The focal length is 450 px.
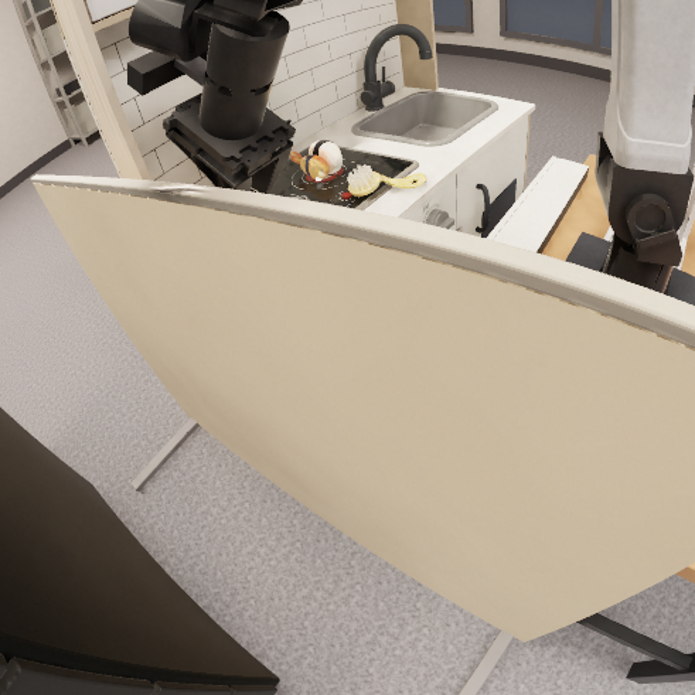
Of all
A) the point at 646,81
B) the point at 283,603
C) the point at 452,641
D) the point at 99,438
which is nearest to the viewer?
the point at 646,81

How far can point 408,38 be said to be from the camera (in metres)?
0.72

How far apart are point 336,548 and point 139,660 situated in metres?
0.55

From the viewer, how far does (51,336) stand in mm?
1559

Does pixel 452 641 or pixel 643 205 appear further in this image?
pixel 452 641

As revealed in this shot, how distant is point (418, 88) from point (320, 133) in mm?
266

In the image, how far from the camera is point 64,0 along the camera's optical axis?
11.17 inches

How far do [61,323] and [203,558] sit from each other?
4.040 feet

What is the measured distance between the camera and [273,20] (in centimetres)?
26.2

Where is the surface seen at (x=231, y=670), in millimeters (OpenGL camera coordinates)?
(-191, -491, -560)

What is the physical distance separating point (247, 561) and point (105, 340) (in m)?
0.99

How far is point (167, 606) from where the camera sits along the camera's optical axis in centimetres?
64.3

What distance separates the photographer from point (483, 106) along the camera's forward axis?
2.315 ft

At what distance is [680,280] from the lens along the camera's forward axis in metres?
0.36

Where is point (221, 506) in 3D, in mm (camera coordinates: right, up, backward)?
(-297, -362, -981)

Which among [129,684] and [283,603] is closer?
[129,684]

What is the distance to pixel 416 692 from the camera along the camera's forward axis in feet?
2.14
